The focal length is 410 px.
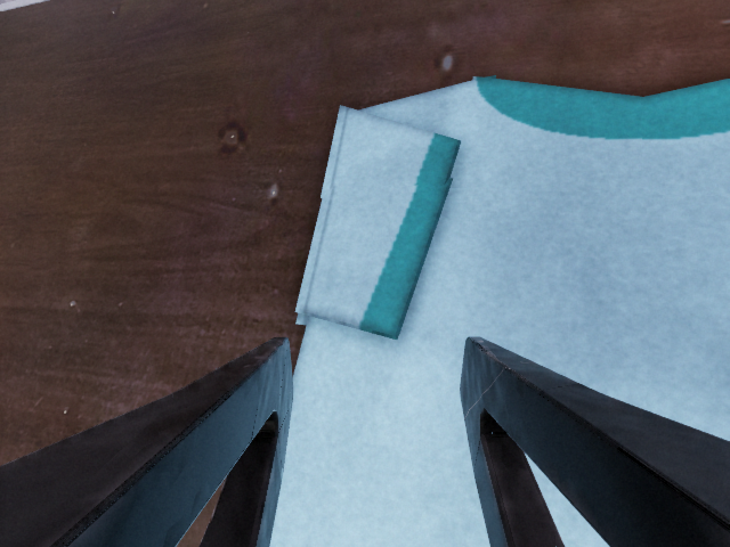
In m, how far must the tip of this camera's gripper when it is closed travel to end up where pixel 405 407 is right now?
0.097

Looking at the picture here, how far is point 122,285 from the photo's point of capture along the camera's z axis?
0.802 feet

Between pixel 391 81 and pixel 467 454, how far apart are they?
0.202 meters

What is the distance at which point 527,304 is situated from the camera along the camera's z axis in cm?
17.1

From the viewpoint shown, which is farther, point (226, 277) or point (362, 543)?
point (226, 277)

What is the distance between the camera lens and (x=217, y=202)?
0.245 m

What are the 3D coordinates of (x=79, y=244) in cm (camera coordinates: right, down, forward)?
(-18.7, -1.9, 26.7)

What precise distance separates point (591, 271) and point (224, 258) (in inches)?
7.26

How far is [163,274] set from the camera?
0.238 m

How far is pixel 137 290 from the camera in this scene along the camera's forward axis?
0.240 m

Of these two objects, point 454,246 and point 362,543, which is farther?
point 454,246

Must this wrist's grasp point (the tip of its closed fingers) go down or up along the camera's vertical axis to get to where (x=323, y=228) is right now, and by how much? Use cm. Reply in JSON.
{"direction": "up", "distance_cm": 4.2}

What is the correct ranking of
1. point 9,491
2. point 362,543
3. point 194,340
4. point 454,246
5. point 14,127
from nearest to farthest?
point 9,491, point 362,543, point 454,246, point 194,340, point 14,127

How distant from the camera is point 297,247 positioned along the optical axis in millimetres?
219

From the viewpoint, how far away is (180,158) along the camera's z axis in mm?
267

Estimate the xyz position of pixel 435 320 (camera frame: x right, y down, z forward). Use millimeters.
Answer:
(31, 21, 180)

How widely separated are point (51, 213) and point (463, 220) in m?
0.282

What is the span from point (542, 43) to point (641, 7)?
0.163ft

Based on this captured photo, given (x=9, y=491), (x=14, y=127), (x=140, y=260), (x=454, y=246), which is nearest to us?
(x=9, y=491)

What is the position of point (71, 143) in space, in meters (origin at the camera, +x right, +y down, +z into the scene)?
(-0.221, -0.098, 0.306)

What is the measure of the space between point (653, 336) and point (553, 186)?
75 mm

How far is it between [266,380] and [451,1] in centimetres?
26.8

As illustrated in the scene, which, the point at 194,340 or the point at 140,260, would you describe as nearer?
the point at 194,340

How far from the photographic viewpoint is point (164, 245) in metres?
0.246

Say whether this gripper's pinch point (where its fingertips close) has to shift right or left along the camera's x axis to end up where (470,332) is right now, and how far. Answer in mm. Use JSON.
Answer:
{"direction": "right", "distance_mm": 43}

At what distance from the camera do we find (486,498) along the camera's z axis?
6.7 cm

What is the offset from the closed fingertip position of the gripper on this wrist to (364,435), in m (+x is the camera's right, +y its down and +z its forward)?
(-0.003, 0.050, 0.089)
